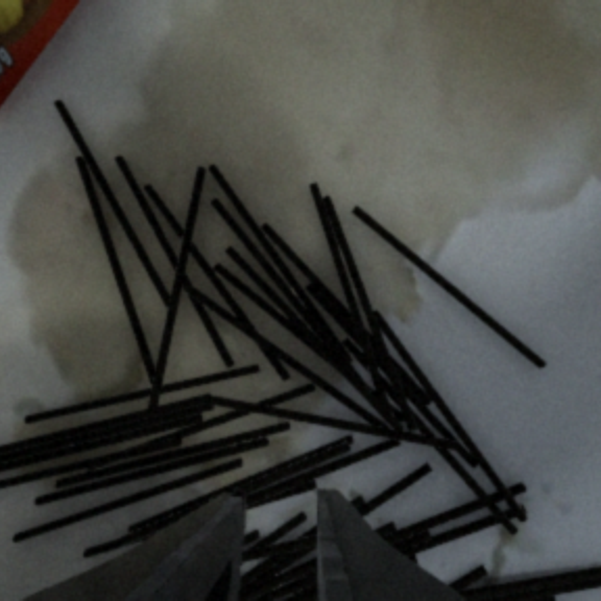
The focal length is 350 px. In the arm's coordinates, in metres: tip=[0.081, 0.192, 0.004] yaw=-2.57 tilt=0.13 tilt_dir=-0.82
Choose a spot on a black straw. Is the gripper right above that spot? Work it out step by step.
Black straw: at (318, 472)
Going straight down, the gripper lands at: (303, 407)
Offset right in the picture ~ 0.008 m
Offset up in the picture ~ -0.029 m
Picture right, in the arm's axes = (cos(yaw), sin(yaw)) = (cos(-2.57), sin(-2.57)) = (-0.841, -0.541)
Picture up, in the arm's axes = (-sin(yaw), cos(yaw)) = (0.541, -0.841)
Move = offset right * picture right + offset up * picture up = 0.008 * (-0.841, -0.541) + (-0.029) * (0.541, -0.841) = (-0.022, 0.020) m
Goal = tip + move = (0.081, 0.192) + (-0.022, 0.020) = (0.059, 0.212) m
Distance to move = sqrt((-0.022)**2 + 0.020**2) = 0.030 m
Lined up (within 0.02 m)? 0.030 >= 0.02, so no
